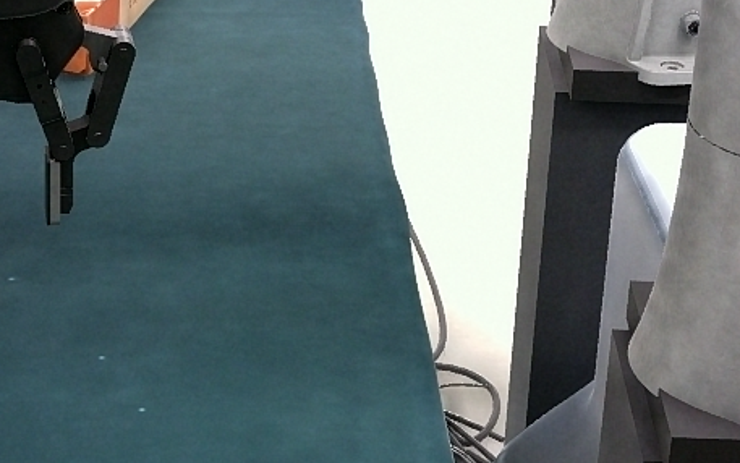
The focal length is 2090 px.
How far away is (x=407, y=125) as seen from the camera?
335.1 cm

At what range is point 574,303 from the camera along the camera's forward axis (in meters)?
1.59

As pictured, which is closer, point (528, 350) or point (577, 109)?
point (577, 109)

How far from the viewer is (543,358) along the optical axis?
5.281 ft

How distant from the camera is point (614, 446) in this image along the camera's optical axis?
1.16 m

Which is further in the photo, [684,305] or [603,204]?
[603,204]

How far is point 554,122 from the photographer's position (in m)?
1.52

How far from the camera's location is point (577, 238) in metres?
1.56

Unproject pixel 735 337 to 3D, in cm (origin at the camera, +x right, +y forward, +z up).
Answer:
(18.2, 104.5, -5.3)

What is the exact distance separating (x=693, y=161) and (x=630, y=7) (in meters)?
0.46

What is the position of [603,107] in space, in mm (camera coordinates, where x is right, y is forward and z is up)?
(169, 1520, 90)

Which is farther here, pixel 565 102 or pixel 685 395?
pixel 565 102

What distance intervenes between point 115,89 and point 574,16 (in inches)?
21.98

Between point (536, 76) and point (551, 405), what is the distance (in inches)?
10.13

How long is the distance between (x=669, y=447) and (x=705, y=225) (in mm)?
112

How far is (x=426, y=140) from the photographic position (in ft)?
10.83

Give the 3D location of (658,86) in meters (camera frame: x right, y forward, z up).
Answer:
(0.206, 1.497, 0.104)

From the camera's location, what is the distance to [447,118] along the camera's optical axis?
338.3 centimetres

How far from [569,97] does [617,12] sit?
0.233 feet

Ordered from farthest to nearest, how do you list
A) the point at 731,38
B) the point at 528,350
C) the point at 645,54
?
the point at 528,350 → the point at 645,54 → the point at 731,38

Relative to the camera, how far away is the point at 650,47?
1.50 meters

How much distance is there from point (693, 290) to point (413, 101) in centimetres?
239.8

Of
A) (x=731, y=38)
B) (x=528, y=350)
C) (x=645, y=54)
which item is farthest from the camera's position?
(x=528, y=350)
